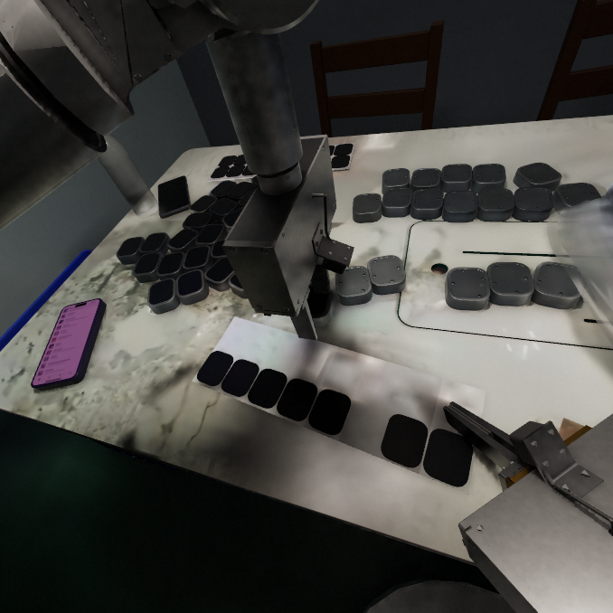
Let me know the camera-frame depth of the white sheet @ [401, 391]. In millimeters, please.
385 mm

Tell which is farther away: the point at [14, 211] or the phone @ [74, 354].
the phone @ [74, 354]

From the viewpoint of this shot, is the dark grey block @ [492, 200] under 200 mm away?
no

